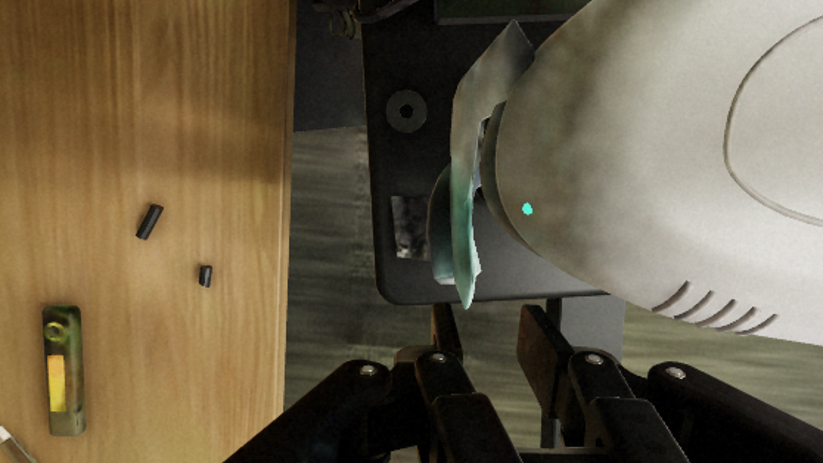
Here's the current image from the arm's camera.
the washer alignment move from the gripper's centerline	left: 34mm, up: 78mm
the craft knife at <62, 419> alignment move from the gripper's centerline	left: 306mm, down: 167mm
pixel <68, 134> alignment move from the gripper's centerline	left: 283mm, up: 56mm
pixel <229, 381> alignment move from the gripper's centerline	left: 176mm, down: 145mm
pixel <196, 114> alignment move from the gripper's centerline	left: 186mm, up: 71mm
